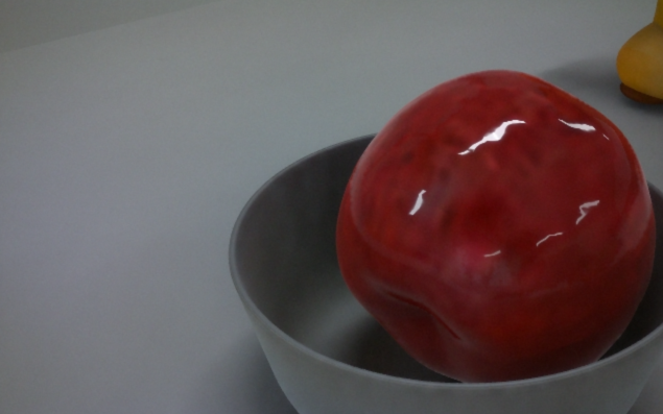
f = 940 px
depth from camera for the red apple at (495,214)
approximately 8.4 inches

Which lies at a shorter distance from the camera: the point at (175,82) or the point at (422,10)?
the point at (175,82)

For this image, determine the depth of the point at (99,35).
approximately 20.2 inches

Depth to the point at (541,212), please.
approximately 8.4 inches

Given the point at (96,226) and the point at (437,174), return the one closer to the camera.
the point at (437,174)

